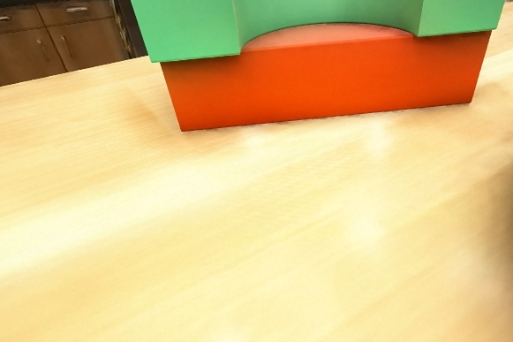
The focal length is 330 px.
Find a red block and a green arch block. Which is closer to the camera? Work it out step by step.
Red block: at (350, 83), depth ≈ 15.8 cm
Green arch block: at (178, 6), depth ≈ 12.4 cm
Comparison: 12.4 < 15.8
Answer: green arch block
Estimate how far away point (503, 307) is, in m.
0.085
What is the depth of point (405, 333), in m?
0.081
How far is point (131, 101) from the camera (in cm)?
19.9
